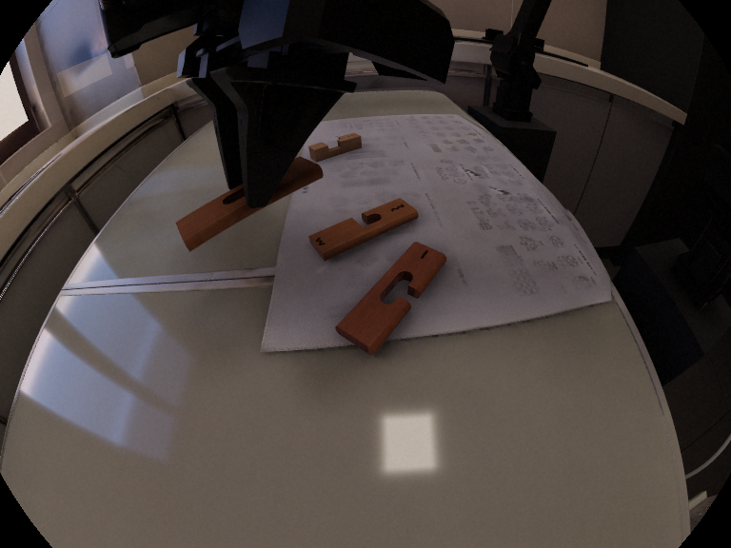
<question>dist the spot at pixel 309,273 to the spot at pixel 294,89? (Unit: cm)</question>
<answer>approx. 13 centimeters</answer>
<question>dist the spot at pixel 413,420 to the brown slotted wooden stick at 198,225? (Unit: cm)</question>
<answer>approx. 15 centimeters</answer>
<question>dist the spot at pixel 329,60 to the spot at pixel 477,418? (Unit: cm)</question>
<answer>approx. 18 centimeters</answer>
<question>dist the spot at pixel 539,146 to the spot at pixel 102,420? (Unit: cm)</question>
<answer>approx. 73 centimeters</answer>
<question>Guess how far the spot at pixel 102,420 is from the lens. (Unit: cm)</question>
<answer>approx. 13 centimeters</answer>
